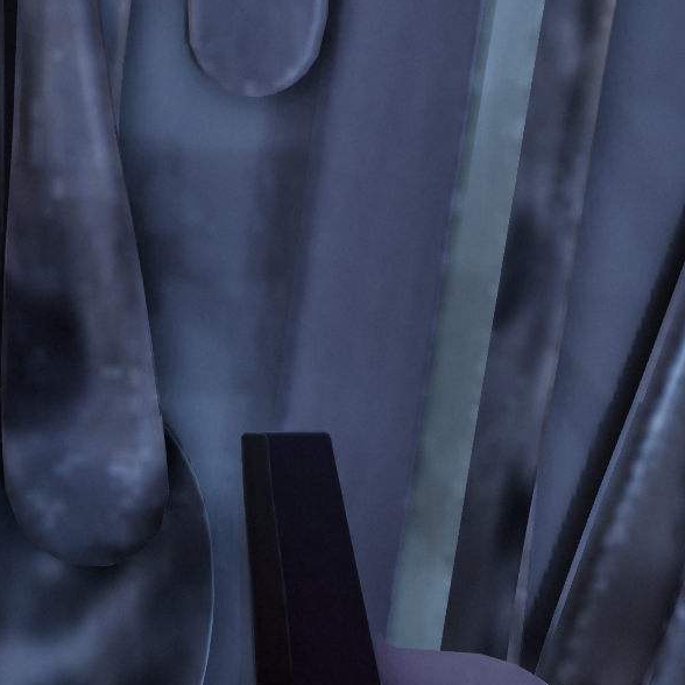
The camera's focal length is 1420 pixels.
[request] My fingers vs pixel (588, 199): how far apart, left to right? A rough figure will do. Reply in plain English.
[reply] With respect to the gripper tips, the lateral displacement of pixel (588, 199) is 2 inches right.
[request] Work out how far the gripper fingertips are from the spoon located at (56, 368). A rough figure will do. Reply in plain English.
[reply] The gap from the gripper tips to the spoon located at (56, 368) is around 2 inches.
[request] Identify whether the end effector should move up or down in the wrist image to point at pixel (588, 199). Reply in plain English.
[reply] Pointing the TCP at pixel (588, 199) means moving it in the image up.
[request] Pixel (131, 41) within 2 inches of the fingers' ends? (Y/N)
[reply] N
